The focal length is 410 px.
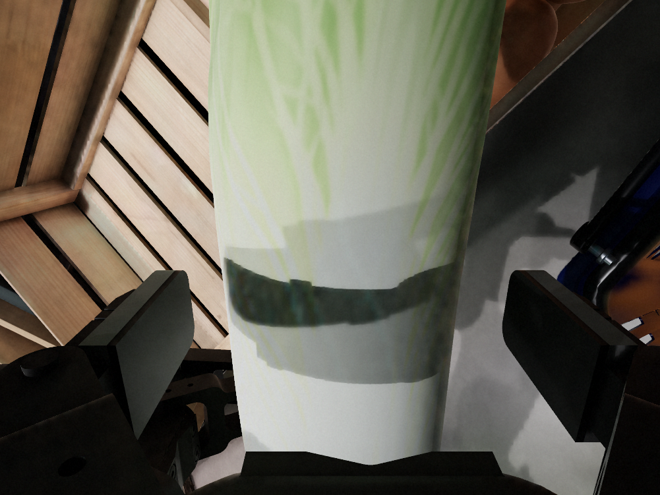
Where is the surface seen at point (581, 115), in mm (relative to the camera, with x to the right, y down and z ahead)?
(380, -200, 616)

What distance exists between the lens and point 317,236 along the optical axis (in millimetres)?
96

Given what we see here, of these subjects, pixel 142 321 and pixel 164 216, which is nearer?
pixel 142 321

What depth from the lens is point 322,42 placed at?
0.07 m

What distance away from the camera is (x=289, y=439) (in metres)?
0.12

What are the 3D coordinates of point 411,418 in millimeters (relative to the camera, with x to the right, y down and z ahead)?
(24, 51, 122)

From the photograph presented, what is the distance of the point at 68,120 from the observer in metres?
0.52

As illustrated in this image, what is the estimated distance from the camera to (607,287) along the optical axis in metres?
0.30

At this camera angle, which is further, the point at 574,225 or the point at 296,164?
the point at 574,225

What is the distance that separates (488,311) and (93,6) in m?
0.70

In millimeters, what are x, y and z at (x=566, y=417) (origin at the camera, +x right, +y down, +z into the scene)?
(48, 34, 82)

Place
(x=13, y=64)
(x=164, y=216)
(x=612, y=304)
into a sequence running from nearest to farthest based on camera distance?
(x=612, y=304), (x=13, y=64), (x=164, y=216)

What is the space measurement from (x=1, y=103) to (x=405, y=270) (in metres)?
0.51

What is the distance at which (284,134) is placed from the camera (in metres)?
0.08

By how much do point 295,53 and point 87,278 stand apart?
59.2 centimetres

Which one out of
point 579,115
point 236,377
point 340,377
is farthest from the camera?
point 579,115

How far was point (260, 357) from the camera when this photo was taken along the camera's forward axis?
0.387ft

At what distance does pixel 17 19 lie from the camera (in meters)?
0.37

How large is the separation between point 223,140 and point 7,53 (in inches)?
17.29

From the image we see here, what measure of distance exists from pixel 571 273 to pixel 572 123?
0.42m

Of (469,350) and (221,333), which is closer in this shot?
(221,333)

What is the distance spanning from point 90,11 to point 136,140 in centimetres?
14.3

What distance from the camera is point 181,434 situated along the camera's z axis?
156 millimetres
